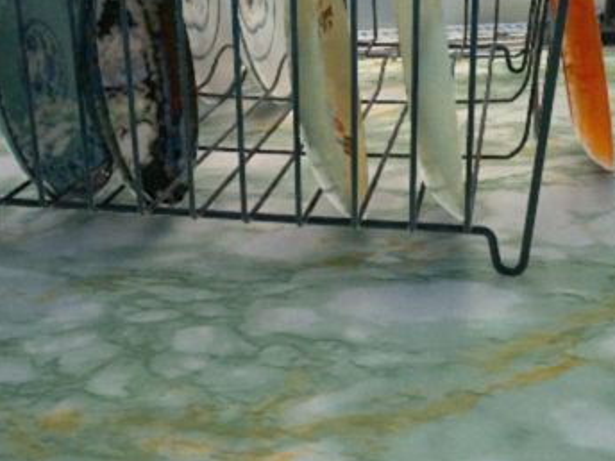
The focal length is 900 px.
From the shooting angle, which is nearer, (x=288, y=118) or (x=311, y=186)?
(x=311, y=186)

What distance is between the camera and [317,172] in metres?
0.417

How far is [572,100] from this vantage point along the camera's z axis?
19.59 inches

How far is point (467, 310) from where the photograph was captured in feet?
1.302

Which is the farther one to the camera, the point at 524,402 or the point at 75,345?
the point at 75,345

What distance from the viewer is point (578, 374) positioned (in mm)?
349

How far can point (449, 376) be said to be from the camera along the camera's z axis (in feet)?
1.151

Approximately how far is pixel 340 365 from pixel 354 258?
0.318ft

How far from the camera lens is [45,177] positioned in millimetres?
477

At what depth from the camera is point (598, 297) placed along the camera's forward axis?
0.403m

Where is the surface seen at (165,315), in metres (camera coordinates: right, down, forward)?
(-0.063, 0.037, 0.402)

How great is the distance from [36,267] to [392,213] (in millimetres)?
190

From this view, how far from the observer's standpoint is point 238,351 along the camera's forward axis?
37.2cm

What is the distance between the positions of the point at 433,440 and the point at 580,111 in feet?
0.816

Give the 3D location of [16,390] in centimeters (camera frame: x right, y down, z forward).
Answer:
(-11.2, 6.1, 35.2)

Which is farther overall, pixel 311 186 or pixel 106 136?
pixel 311 186

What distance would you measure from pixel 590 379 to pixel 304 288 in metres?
0.136
